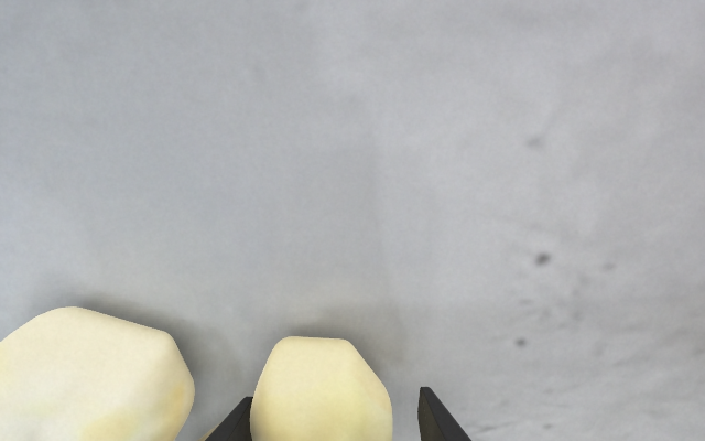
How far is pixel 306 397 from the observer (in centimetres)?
8.0

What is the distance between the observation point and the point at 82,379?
3.17 inches

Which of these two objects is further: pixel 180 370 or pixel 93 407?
pixel 180 370

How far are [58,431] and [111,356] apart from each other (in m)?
0.02

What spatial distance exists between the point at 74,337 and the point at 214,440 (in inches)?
2.12

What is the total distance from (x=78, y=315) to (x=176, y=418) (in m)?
0.05

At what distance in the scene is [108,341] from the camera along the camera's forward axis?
89mm

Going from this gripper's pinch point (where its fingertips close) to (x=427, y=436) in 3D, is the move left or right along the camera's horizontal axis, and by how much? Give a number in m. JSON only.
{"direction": "right", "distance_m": 0.028}

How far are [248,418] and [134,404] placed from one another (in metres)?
0.03

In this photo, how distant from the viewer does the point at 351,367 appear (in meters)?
0.09

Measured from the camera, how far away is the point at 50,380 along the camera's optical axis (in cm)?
7.8

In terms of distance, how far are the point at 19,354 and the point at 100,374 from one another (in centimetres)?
2.0

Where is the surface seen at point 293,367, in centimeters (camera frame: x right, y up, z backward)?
(-1.8, -4.4, -8.6)

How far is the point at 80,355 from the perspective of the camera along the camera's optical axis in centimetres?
8.3

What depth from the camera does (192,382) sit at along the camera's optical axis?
0.348 feet

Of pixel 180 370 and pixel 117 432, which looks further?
pixel 180 370

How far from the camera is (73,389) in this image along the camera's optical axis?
0.08 m

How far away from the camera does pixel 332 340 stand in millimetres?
100

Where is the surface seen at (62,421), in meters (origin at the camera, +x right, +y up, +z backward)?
(-0.077, -0.054, -0.076)

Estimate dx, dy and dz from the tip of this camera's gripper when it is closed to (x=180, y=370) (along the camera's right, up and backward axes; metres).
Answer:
(-0.055, 0.011, 0.000)

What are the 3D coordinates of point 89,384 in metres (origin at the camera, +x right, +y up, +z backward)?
(-0.074, -0.046, -0.081)

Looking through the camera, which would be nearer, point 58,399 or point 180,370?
point 58,399

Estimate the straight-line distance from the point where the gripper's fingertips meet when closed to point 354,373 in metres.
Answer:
0.02
